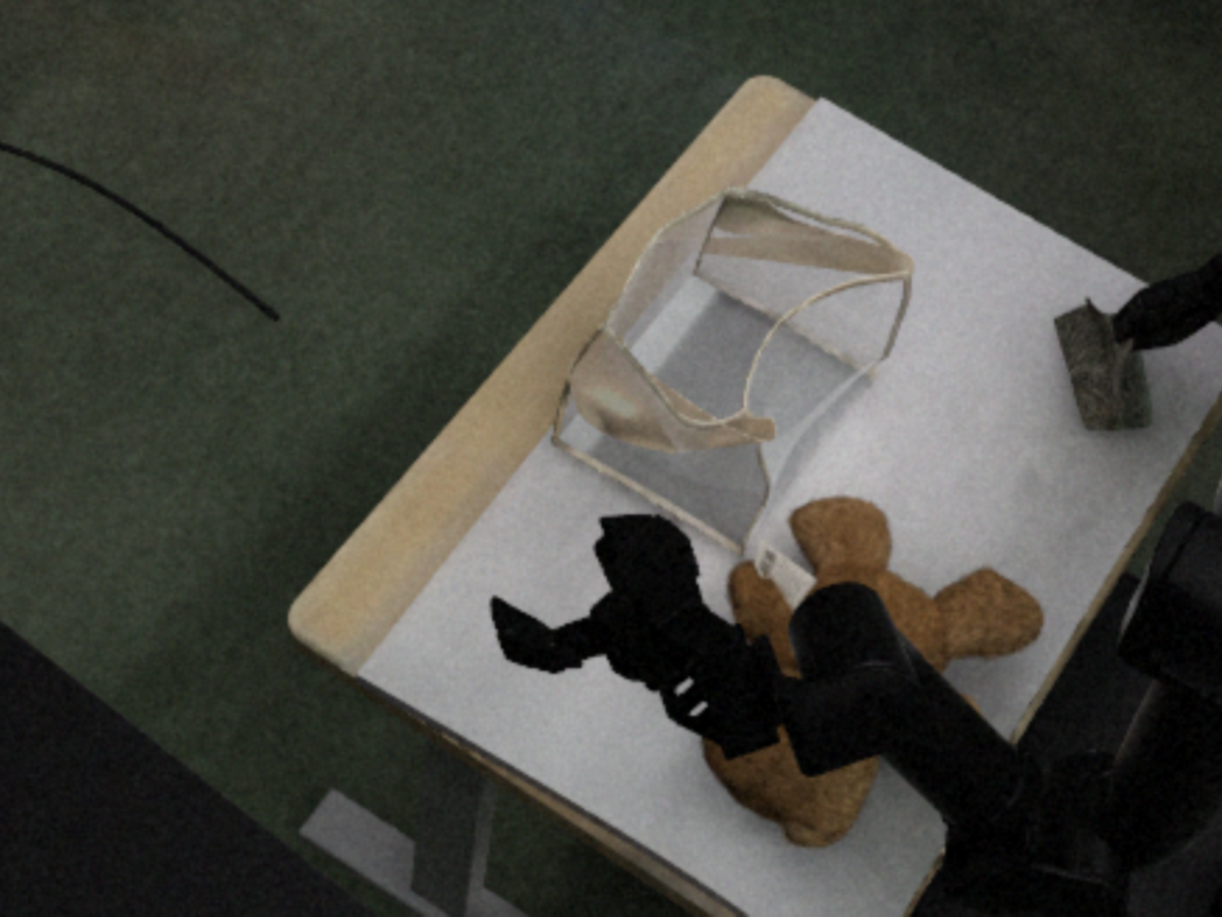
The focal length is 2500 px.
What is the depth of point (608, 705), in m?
2.21
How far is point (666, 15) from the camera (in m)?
3.45
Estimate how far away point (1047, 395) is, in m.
2.45
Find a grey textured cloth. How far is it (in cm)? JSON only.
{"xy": [1103, 398], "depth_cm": 242.2}
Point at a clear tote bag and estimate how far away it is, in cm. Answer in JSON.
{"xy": [725, 426], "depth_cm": 213.3}
